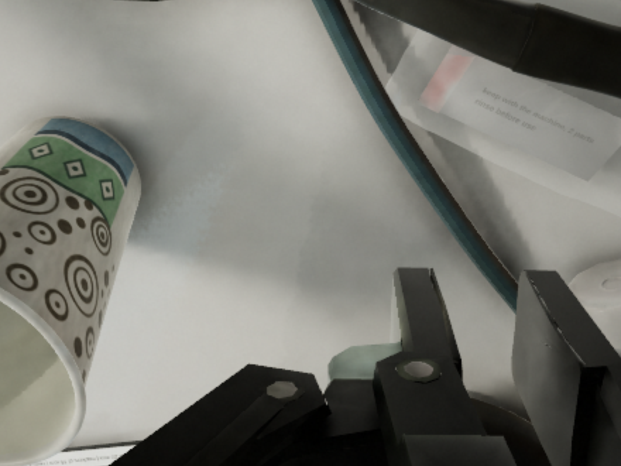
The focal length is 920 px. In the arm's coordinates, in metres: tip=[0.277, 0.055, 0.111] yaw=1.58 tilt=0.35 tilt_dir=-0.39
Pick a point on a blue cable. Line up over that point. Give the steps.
Blue cable: pixel (400, 133)
Going straight down, the gripper lands at: (468, 17)
Error right in the picture ≈ -0.017 m
Error up in the picture ≈ -0.053 m
Picture right, in the arm's axes = (cos(yaw), sin(yaw)) = (cos(1.58), sin(1.58)) = (-0.009, 1.000)
Picture up, in the arm's axes = (-sin(yaw), cos(yaw)) = (-1.000, -0.009)
Move = error right × picture right + error up × picture up = -0.017 × (-0.009, 1.000) + (-0.053) × (-1.000, -0.009) = (0.053, -0.017) m
New position = tip + move = (0.277, 0.055) + (0.053, -0.017) = (0.330, 0.038) m
Distance to move = √(0.053² + (-0.017)²) = 0.056 m
Lined up before moving (within 0.02 m)? 0.056 ≥ 0.02, so no
